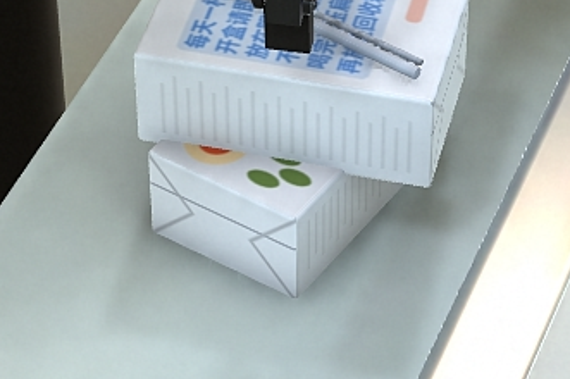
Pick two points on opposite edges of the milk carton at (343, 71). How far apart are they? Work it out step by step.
Actual size ≈ 11.1 cm
Opposite edges: (141, 38), (459, 90)
Apparent size = √((459 - 141)² + (90 - 38)²) = 322 px
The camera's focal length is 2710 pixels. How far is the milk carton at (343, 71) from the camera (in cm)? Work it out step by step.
Depth = focal length × actual size / apparent size = 2710 × 11.1 / 322 = 93.4 cm
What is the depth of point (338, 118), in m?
0.918
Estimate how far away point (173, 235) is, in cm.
95.6
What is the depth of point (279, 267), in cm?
93.4
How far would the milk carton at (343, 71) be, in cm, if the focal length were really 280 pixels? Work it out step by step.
Depth = focal length × actual size / apparent size = 280 × 11.1 / 322 = 9.7 cm
